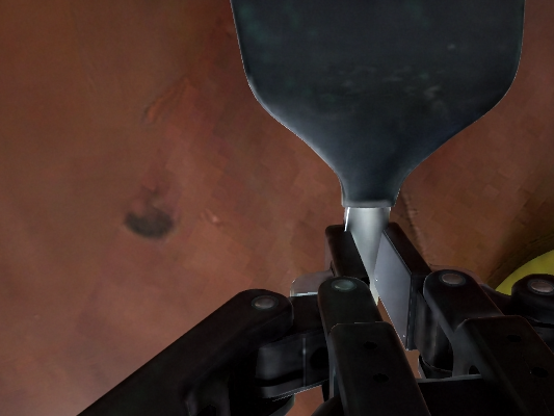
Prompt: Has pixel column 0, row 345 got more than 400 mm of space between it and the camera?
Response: no

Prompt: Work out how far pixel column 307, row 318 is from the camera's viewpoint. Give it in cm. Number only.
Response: 12.5

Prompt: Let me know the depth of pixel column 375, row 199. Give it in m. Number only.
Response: 0.151

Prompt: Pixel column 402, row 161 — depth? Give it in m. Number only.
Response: 0.143

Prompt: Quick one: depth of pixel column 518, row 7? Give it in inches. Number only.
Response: 5.2

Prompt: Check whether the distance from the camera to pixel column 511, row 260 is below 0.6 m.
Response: yes

